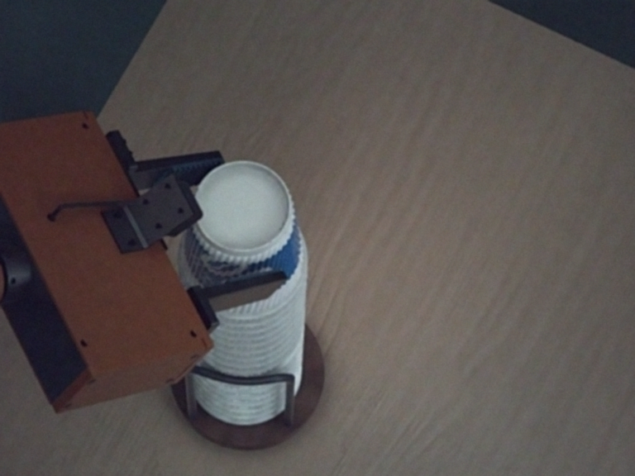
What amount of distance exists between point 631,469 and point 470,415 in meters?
0.118

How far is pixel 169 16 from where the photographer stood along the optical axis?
188.4 cm

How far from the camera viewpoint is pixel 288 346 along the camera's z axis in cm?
164.5

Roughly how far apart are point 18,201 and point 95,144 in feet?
0.243

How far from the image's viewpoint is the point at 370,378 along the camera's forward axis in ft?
5.878

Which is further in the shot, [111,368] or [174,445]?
[174,445]

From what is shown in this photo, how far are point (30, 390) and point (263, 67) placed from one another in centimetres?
29.6

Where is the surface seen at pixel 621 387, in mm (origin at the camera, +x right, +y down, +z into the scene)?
(213, 105, 1794)

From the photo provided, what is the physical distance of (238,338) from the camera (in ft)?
5.197

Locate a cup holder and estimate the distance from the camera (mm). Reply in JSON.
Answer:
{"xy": [299, 410], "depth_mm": 1770}

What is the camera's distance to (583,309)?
5.948 feet

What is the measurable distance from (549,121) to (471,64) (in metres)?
0.072

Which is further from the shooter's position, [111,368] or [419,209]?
[419,209]

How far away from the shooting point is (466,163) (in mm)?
1849

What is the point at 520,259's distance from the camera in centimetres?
182.5

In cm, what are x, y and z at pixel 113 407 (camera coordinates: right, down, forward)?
(-14.2, 11.8, 178.0)

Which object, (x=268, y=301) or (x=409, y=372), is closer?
(x=268, y=301)

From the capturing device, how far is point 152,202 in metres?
1.409
